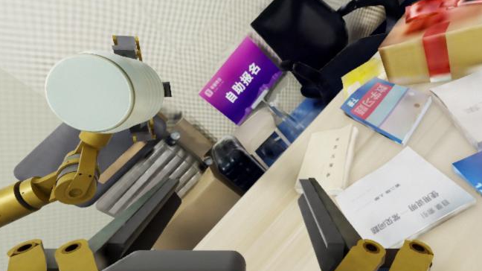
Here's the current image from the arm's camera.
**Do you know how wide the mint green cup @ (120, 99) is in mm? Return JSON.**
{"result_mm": 69}

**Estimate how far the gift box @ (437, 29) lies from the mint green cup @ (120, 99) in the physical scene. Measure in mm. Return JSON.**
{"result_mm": 617}

